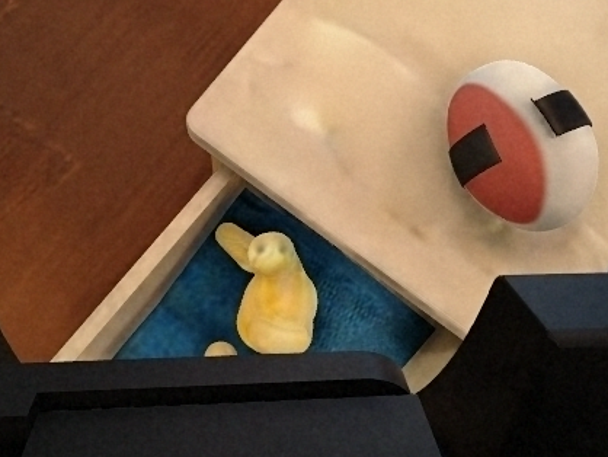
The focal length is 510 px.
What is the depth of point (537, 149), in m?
0.142
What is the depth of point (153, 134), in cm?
27.3
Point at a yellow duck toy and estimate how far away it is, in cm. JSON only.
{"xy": [265, 320], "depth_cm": 18.7}
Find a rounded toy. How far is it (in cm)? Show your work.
Position in the image: (530, 176)
Edge pixels: (459, 82), (584, 207)
Size in the image = √((584 - 459)² + (207 - 82)²) = 177 px
Real size ≈ 5.2 cm
Distance from the camera = focal length × real size / size in the image = 510 × 5.2 / 177 = 15.0 cm
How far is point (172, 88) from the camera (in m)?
0.279
